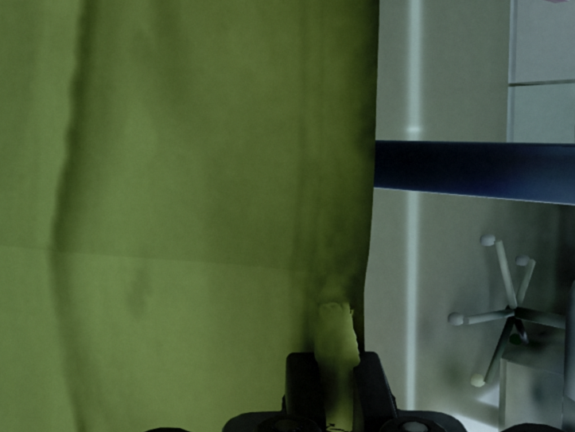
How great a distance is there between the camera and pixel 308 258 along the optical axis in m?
0.149

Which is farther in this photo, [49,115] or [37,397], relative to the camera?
[37,397]

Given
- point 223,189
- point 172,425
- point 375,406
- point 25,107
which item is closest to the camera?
point 375,406

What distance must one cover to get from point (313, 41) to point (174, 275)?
0.077 metres

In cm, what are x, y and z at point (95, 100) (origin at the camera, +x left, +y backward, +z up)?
(6.0, -19.4, 3.6)

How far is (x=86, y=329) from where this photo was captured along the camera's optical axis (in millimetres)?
208

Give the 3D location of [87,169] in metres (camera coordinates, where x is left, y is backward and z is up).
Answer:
(0.064, -0.198, 0.015)

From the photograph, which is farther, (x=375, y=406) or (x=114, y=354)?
(x=114, y=354)

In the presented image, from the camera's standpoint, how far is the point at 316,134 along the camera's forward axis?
0.150 metres

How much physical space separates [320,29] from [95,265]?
10.5 centimetres

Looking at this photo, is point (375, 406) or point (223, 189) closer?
point (375, 406)

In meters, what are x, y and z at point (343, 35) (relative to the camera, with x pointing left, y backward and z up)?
(-0.013, -0.144, 0.042)

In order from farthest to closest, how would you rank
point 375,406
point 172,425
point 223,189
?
point 172,425 → point 223,189 → point 375,406

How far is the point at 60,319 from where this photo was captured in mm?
216

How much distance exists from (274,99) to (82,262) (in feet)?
0.297

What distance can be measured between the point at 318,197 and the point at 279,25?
4.4 cm

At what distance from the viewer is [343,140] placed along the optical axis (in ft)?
0.478

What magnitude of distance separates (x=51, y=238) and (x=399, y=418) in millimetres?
146

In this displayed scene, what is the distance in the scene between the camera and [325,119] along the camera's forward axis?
14.8 centimetres

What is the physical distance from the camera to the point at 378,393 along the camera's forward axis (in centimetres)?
12.1

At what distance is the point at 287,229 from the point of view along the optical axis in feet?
0.507

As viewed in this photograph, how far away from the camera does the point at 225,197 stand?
0.167 m

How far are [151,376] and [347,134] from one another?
101 mm
